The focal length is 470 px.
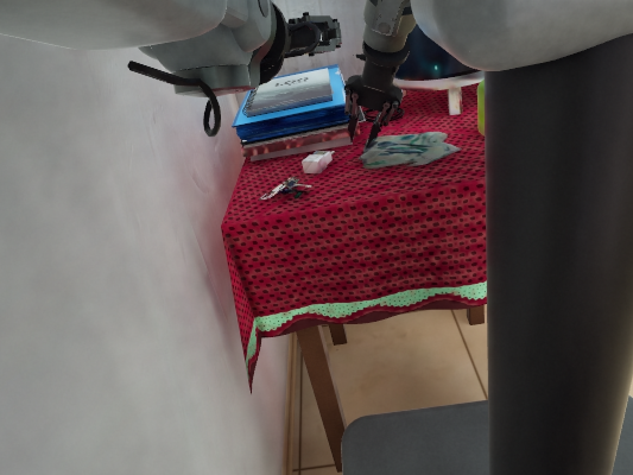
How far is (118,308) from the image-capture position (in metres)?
0.489

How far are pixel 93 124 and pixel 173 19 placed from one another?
32.2 cm

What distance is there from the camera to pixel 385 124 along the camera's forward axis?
0.772 m

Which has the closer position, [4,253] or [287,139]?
[4,253]

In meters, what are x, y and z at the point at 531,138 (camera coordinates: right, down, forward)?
(0.142, -0.065, 0.309)

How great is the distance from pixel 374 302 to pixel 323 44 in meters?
0.431

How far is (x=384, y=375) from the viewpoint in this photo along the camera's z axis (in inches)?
53.53

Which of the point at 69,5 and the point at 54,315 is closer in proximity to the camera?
the point at 69,5

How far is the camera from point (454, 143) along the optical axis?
810mm

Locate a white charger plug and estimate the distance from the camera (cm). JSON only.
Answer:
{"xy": [312, 160], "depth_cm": 80.3}

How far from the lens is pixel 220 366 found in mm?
782

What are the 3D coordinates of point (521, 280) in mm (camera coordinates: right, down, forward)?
(163, 34, 372)

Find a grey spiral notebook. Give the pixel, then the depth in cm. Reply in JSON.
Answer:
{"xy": [322, 90], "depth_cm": 91.5}

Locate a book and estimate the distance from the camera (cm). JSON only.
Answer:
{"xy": [295, 144], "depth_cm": 88.6}

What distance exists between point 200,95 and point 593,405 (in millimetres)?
420

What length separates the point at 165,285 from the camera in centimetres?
61.6

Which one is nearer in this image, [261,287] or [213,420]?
[213,420]

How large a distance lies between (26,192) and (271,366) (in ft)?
2.860

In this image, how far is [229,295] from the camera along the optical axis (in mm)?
902

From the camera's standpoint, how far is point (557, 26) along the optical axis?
246mm
